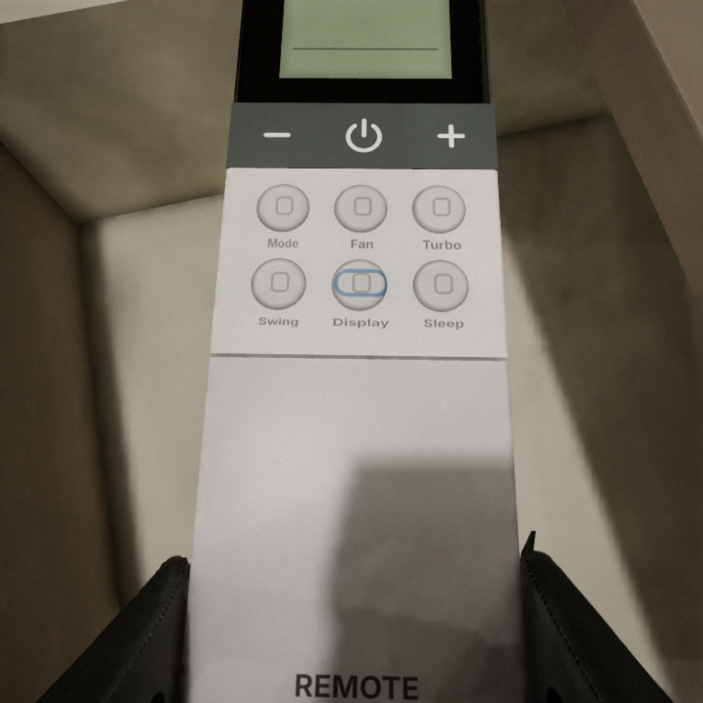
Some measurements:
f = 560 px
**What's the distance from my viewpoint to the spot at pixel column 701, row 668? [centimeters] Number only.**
20.6

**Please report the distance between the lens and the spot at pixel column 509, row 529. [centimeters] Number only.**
9.3

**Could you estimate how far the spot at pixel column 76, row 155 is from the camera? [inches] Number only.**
8.7

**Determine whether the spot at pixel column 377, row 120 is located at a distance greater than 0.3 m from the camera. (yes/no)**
No

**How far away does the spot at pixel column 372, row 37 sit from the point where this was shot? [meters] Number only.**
0.120

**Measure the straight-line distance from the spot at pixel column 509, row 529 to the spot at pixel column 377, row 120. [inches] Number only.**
3.2

